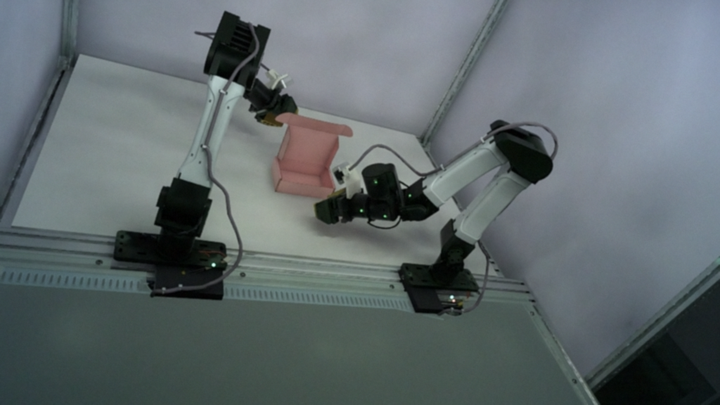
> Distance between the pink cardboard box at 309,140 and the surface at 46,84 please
About 2.2 feet, straight-line.
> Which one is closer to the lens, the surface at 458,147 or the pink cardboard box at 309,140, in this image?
The pink cardboard box at 309,140 is closest.
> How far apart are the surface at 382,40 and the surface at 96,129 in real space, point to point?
3.0 feet or so.
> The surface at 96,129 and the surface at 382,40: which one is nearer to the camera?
Should be the surface at 96,129.
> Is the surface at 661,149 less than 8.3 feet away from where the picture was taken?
Yes
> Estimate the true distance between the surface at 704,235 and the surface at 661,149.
Best guess: 0.7 feet.
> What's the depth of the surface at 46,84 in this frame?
I'd estimate 4.1 feet.
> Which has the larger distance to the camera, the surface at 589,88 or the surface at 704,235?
The surface at 589,88 is further.
